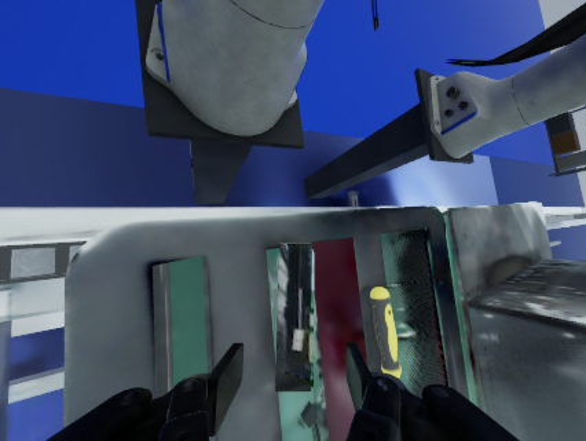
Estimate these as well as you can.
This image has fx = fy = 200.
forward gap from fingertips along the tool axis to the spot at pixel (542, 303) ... 15.0 cm
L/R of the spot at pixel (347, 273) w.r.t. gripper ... right
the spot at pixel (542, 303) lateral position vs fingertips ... right by 32.3 cm
